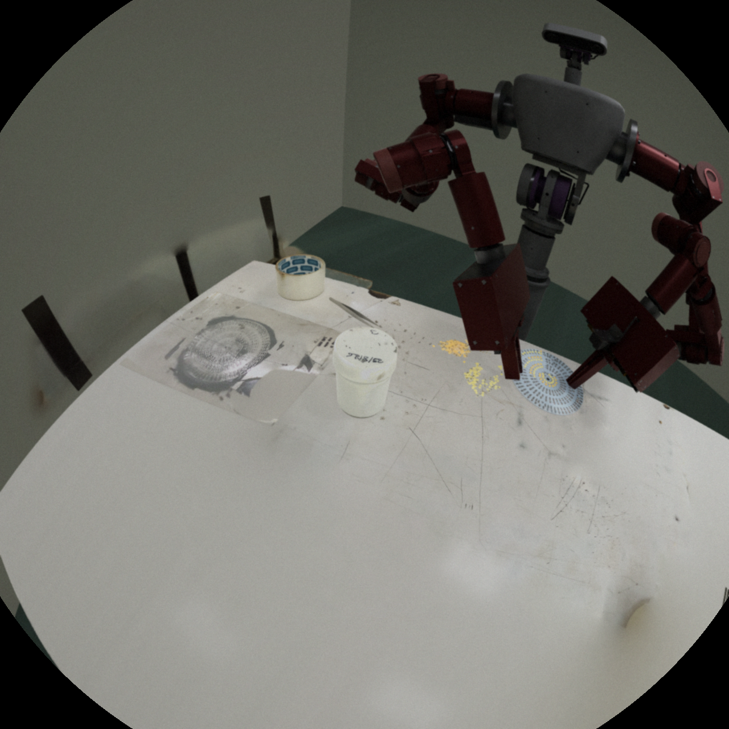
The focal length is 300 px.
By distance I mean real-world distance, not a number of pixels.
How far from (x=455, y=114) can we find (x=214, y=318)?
31.88 inches

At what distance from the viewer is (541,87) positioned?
0.369m

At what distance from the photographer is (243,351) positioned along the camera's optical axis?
16.34 inches

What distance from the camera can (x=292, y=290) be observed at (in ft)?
1.639

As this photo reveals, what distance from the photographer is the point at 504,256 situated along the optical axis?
308mm

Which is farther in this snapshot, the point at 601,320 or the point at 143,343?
the point at 143,343

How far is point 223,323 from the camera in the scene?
0.461 m

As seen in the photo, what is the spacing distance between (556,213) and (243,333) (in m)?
0.756

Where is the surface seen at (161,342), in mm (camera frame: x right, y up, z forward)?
(-343, 38, 422)

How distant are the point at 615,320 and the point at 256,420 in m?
0.510

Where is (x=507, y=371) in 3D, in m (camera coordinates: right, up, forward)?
(0.200, -0.009, 0.385)

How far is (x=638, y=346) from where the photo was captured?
27.9 cm

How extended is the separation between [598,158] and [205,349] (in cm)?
88.7

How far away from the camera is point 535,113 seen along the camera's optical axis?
42.3 centimetres

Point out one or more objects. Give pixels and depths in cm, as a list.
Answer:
- clear stencil sheet (278, 355): 41.3 cm
- white jar (364, 405): 32.6 cm

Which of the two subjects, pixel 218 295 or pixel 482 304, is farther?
pixel 218 295

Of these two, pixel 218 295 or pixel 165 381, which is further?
pixel 218 295

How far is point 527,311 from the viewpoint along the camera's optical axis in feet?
2.497
